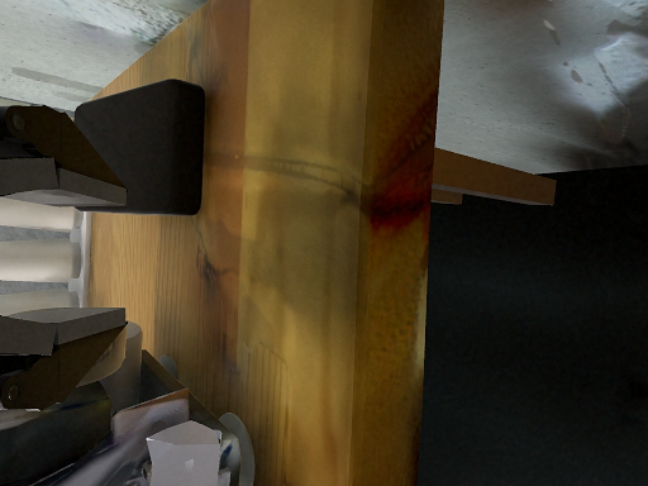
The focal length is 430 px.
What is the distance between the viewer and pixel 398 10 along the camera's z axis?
16.1 cm

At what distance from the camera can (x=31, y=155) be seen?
113 mm

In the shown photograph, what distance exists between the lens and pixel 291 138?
19.5cm

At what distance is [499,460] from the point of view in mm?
941

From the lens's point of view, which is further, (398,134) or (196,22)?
(196,22)

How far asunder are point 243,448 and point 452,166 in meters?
0.515

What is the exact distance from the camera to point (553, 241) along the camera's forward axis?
863 millimetres

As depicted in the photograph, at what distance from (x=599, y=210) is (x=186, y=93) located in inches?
32.03

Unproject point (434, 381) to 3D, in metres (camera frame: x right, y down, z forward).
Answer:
(0.279, 0.349, 1.072)

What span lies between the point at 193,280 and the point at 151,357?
0.065m

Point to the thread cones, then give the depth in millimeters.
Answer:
(60, 253), 475 millimeters

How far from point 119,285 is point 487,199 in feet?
2.678

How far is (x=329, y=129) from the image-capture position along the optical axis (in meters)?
0.175

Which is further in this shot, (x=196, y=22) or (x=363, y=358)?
(x=196, y=22)

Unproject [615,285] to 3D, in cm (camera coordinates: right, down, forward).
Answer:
(53.4, 7.8, 78.0)

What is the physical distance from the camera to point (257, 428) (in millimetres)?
213

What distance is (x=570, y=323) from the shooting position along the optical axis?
32.94 inches

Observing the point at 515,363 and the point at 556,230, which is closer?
the point at 556,230
